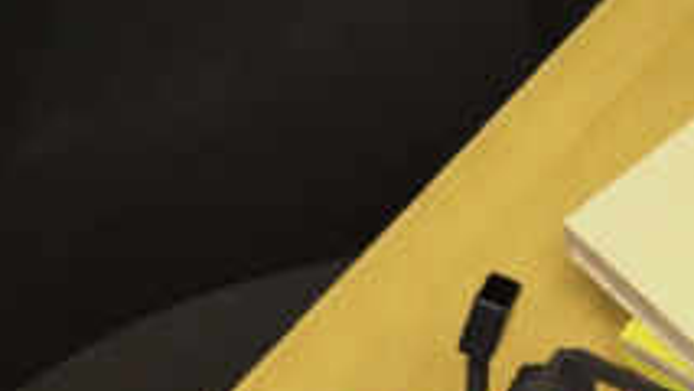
Input: How far would I have to move to get from the spot at pixel (539,369) to the spot at pixel (509,288) in a straight line? In feet, please.
Output: 0.3 feet.
Input: Determine the distance from the spot at pixel (474,311) to the spot at pixel (692,236). In feet, please.
Output: 0.7 feet.
Input: At what distance from the camera does the spot at pixel (506,304) appear? In feet, please.
Output: 8.6 feet.
Input: Looking at this photo, what's the depth of the spot at pixel (509,288)? In feet, please.
Output: 8.6 feet.
